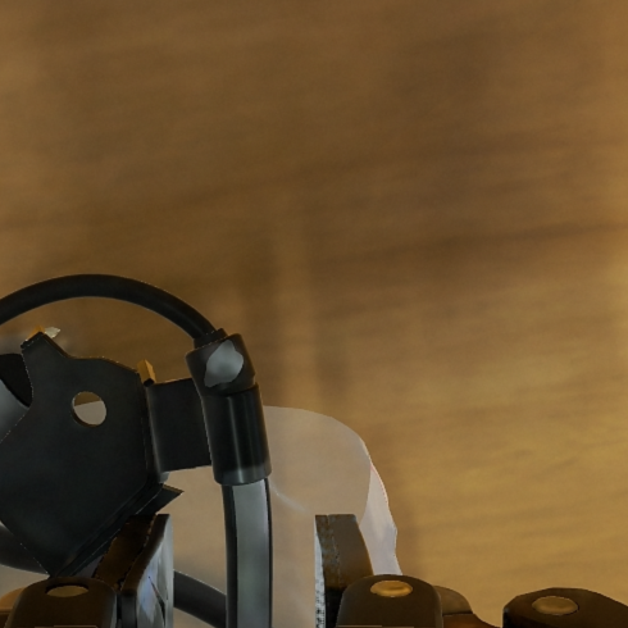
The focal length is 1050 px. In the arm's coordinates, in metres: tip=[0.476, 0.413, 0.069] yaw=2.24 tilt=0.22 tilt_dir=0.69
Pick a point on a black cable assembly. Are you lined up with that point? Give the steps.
Black cable assembly: at (42, 492)
Spot straight below the gripper: (245, 554)
Gap right in the picture ≈ -0.039 m
Gap up in the picture ≈ 0.000 m
Picture right, in the arm's axes = (cos(yaw), sin(yaw)) = (cos(2.24), sin(2.24)) = (-0.620, 0.784)
Picture up, in the arm's axes = (-sin(yaw), cos(yaw)) = (-0.784, -0.620)
Move = gap right * picture right + gap up * picture up = -0.039 * (-0.620, 0.784) + 0.000 * (-0.784, -0.620) = (0.024, -0.031) m
New position = tip + move = (0.476, 0.413) + (0.024, -0.031) = (0.500, 0.382) m
Length of the move = sqrt(0.024^2 + (-0.031)^2) = 0.039 m
Lined up (within 0.02 m)? 0.039 >= 0.02, so no
